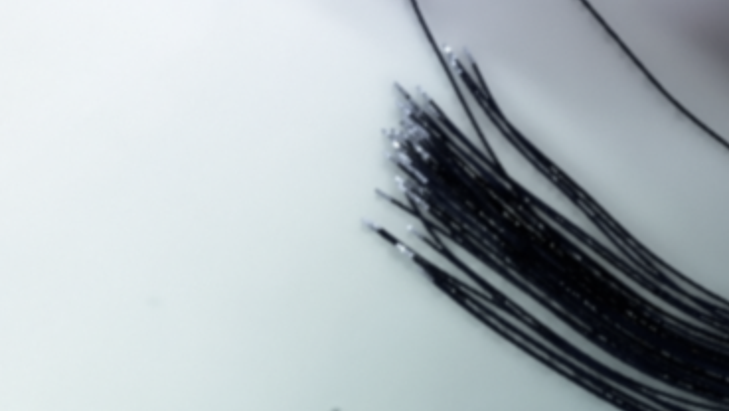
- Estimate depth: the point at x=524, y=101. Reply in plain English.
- The point at x=524, y=101 sits about 64.2 centimetres away.
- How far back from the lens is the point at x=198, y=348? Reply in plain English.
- It's 64.9 centimetres away.
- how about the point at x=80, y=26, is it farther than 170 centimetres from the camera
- No.
